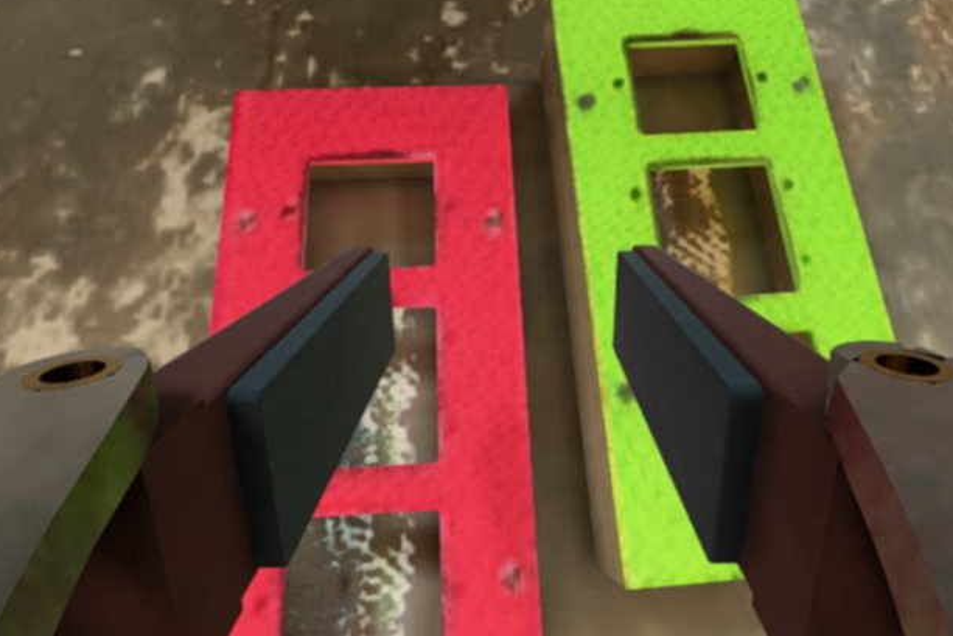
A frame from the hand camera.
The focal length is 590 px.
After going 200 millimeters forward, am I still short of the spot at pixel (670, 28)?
no
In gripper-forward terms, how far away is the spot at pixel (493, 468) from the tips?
Around 18 millimeters forward.
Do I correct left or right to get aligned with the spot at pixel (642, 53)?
I'm going with right.
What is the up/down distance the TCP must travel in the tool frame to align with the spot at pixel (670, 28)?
Approximately 60 millimeters up.
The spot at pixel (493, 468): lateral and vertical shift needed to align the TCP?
It needs 3 millimeters left and 49 millimeters down.
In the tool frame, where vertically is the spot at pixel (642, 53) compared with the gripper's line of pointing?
Offset is 55 millimeters up.
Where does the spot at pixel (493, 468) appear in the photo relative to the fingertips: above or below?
In the photo, the spot at pixel (493, 468) is below the fingertips.
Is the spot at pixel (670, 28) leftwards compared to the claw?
no
